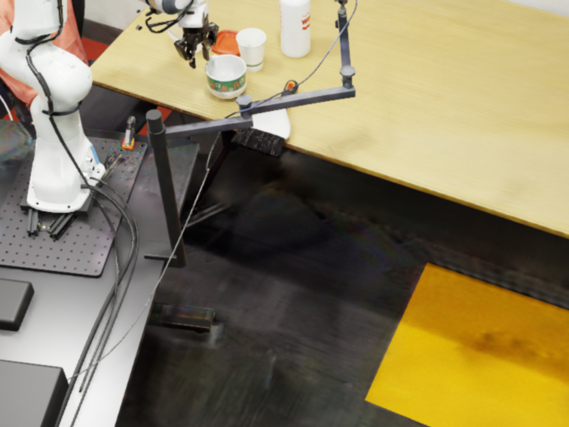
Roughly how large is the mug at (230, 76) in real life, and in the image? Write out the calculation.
Physical span ≈ 11.7 cm
Endpoints: (205, 76), (246, 76)
Apparent span = 246 - 205 = 41 px
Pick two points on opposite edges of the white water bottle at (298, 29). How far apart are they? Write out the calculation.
Physical span ≈ 9.1 cm
Endpoints: (280, 29), (310, 29)
Apparent span = 310 - 280 = 30 px
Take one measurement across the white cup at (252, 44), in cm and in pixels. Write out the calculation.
Physical span ≈ 12.6 cm
Endpoints: (248, 28), (259, 70)
Apparent span = √((259 - 248)² + (70 - 28)²) = 43 px
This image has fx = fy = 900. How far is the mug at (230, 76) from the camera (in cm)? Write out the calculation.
Depth = focal length · physical span / apparent span = 900 · 11.7 / 41 = 256.8 cm
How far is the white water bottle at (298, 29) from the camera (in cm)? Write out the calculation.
Depth = focal length · physical span / apparent span = 900 · 9.1 / 30 = 273.0 cm
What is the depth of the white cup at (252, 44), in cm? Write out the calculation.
Depth = focal length · physical span / apparent span = 900 · 12.6 / 43 = 263.7 cm
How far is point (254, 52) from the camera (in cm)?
268.1
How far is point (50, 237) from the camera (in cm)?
222.9
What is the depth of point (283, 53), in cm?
280.7
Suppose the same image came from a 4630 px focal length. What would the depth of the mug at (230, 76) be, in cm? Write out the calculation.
Depth = focal length · physical span / apparent span = 4630 · 11.7 / 41 = 1321.2 cm
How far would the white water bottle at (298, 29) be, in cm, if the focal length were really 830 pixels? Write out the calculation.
Depth = focal length · physical span / apparent span = 830 · 9.1 / 30 = 251.8 cm
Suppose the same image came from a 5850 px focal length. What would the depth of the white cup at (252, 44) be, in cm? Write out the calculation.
Depth = focal length · physical span / apparent span = 5850 · 12.6 / 43 = 1714.2 cm
